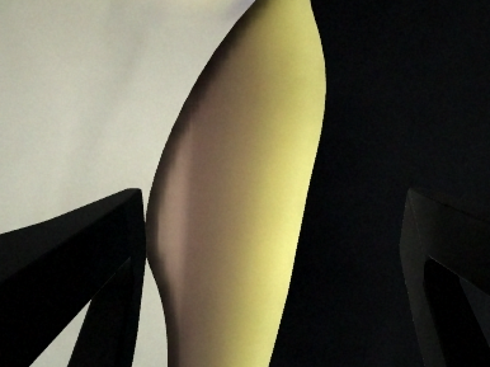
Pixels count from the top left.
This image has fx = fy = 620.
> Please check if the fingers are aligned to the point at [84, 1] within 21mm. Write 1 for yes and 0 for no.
0
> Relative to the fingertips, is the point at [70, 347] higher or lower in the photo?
In the photo, the point at [70, 347] appears lower than the fingertips.
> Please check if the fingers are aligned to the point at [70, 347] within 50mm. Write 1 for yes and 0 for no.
0
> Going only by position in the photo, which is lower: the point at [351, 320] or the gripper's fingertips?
In the photo, the point at [351, 320] appears lower than the gripper's fingertips.
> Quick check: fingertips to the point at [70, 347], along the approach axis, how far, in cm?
Along where the gripper points, the separation between its tips and the point at [70, 347] is 5.5cm.
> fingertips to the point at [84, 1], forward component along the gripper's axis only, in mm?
The approach-axis offset between the TCP and the point at [84, 1] is 27mm.
